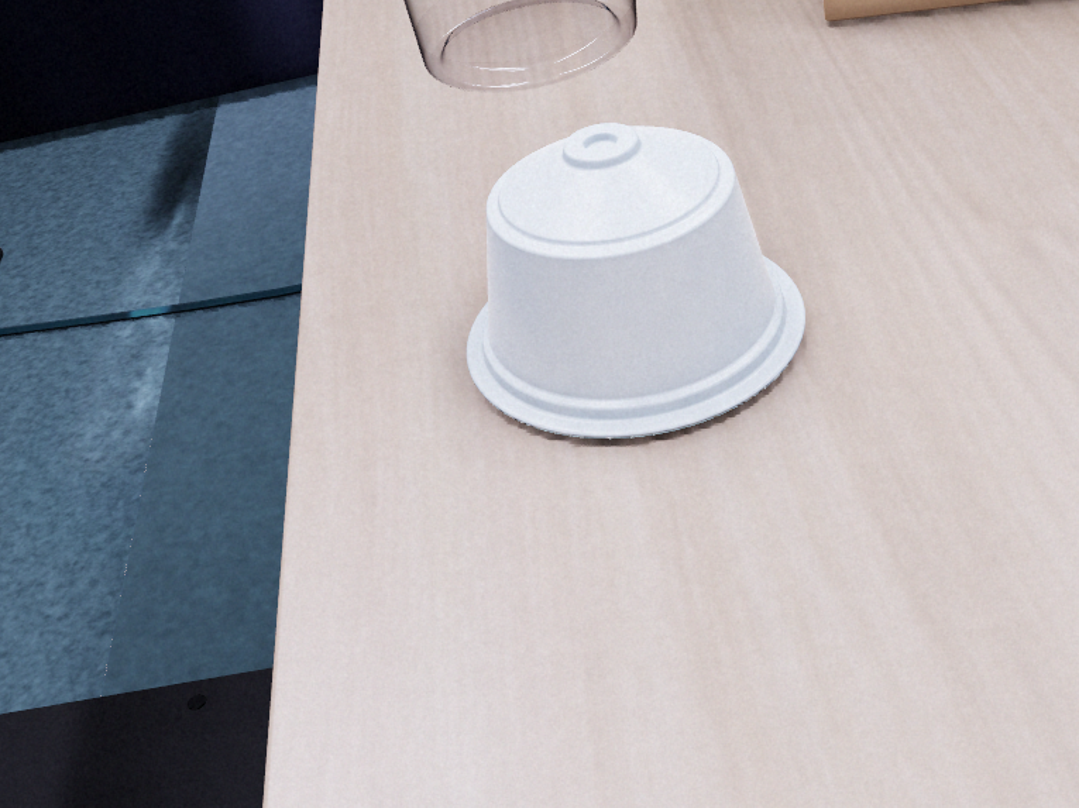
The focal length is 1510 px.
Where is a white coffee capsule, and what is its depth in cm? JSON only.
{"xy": [629, 279], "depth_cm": 21.5}
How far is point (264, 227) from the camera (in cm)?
168.7
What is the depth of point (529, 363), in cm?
22.9
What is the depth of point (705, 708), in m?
0.18
